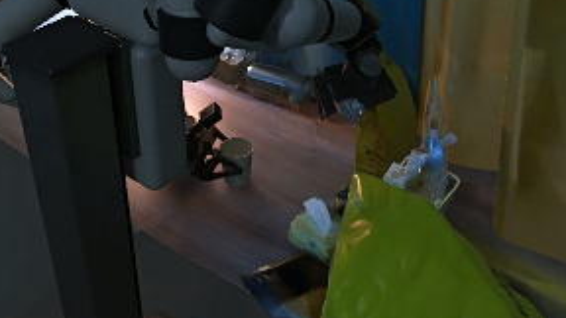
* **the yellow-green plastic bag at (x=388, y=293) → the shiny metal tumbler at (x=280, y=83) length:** 79 cm
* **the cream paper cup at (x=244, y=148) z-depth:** 165 cm
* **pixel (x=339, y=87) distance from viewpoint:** 125 cm
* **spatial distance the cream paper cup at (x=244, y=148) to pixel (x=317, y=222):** 27 cm
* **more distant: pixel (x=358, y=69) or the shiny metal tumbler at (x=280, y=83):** the shiny metal tumbler at (x=280, y=83)
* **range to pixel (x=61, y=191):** 126 cm
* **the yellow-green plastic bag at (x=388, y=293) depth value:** 120 cm
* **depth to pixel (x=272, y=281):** 142 cm
